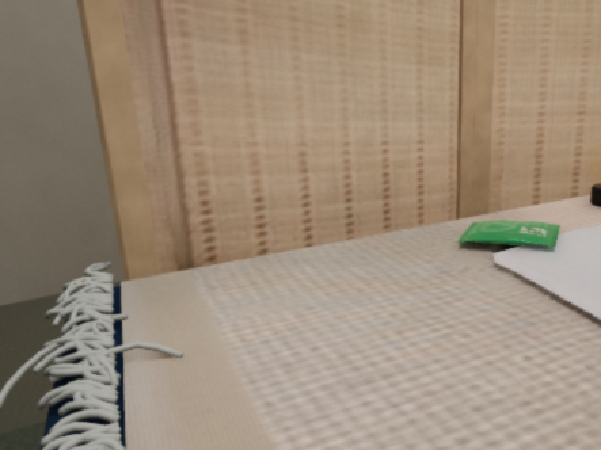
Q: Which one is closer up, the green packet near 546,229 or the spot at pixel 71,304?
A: the spot at pixel 71,304
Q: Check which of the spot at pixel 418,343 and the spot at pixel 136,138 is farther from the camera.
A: the spot at pixel 136,138
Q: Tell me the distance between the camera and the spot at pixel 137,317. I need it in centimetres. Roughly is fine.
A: 42 cm
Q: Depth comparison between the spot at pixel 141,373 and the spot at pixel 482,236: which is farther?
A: the spot at pixel 482,236
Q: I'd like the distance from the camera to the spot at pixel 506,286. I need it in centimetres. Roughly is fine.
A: 42 cm
